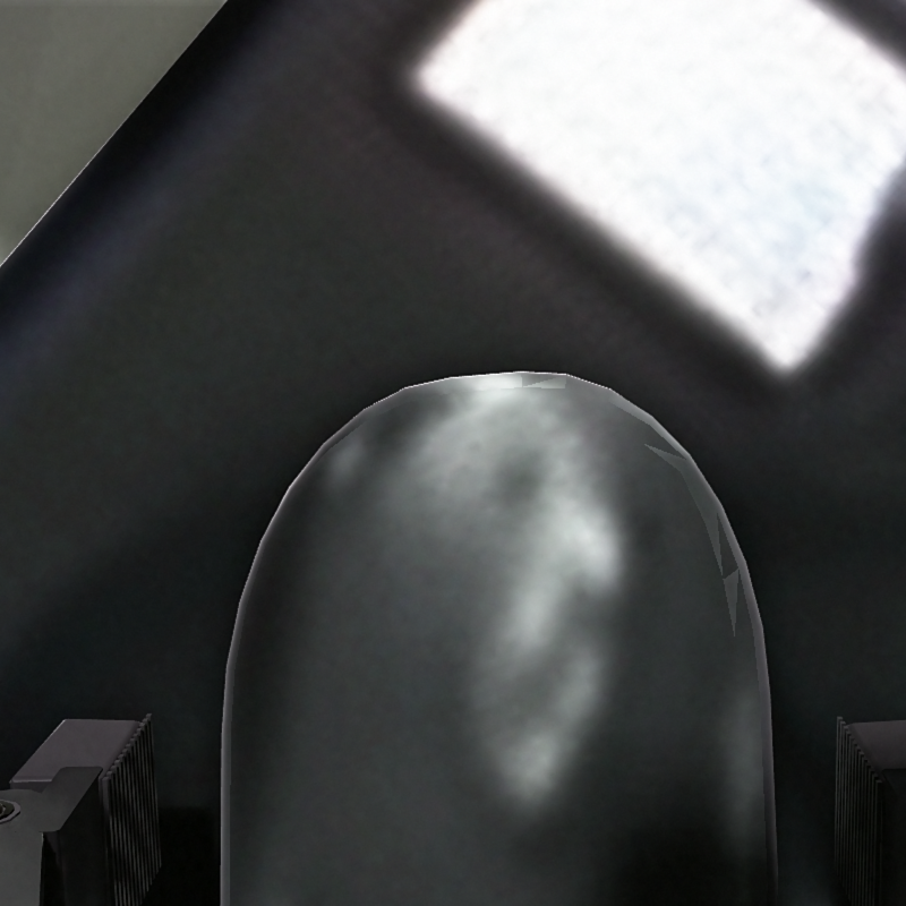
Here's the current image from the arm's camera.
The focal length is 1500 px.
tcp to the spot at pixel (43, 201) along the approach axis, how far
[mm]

87 mm along the approach axis.

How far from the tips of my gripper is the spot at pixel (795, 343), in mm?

It measures 65 mm.

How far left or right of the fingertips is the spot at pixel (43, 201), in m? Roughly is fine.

0.07 m left.

